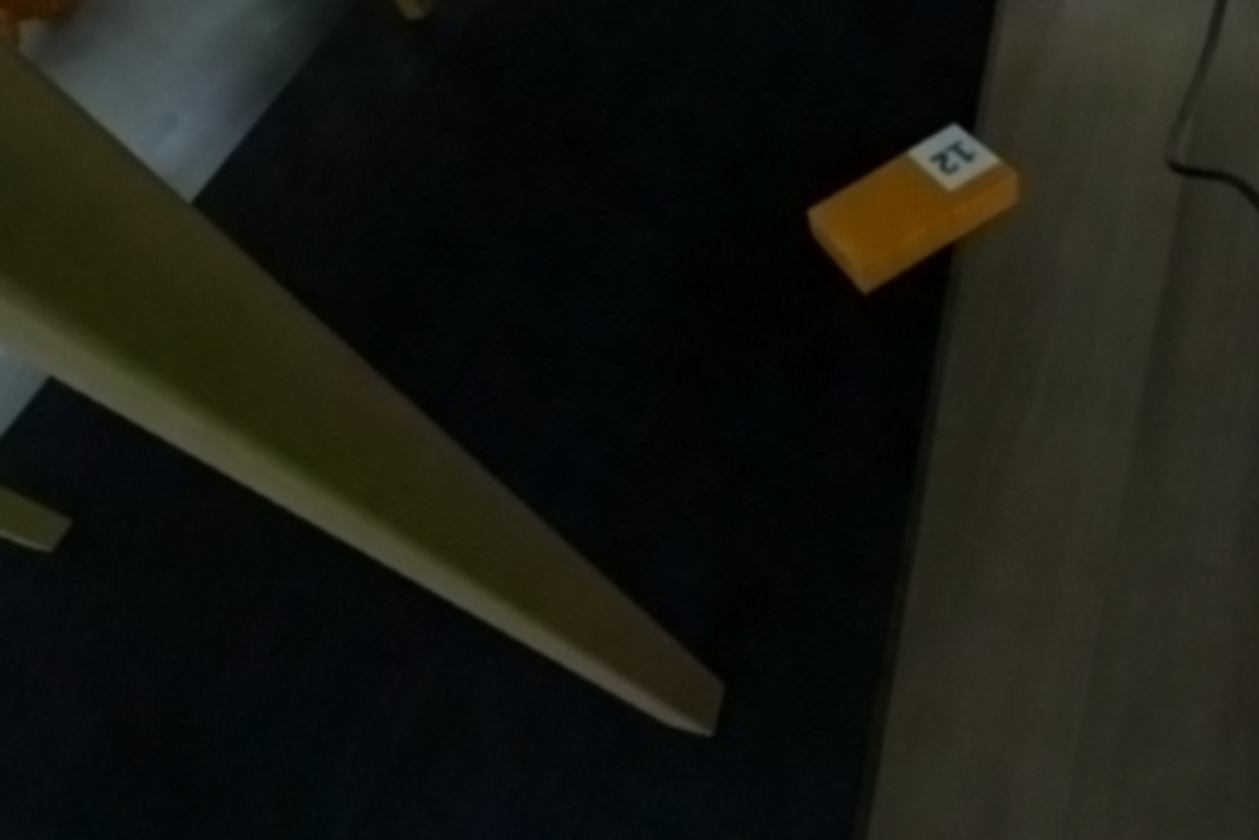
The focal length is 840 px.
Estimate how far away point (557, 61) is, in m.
0.646
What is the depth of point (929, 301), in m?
0.421
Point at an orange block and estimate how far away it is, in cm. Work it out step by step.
Pixel: (910, 224)
Endpoints: (830, 256), (996, 156)
Apparent size = sqrt((996 - 830)^2 + (256 - 156)^2) = 194 px
Actual size ≈ 10.0 cm
Distance = focal length * actual size / apparent size = 840 * 10.0 / 194 = 43.3 cm
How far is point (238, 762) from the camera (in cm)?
37.8
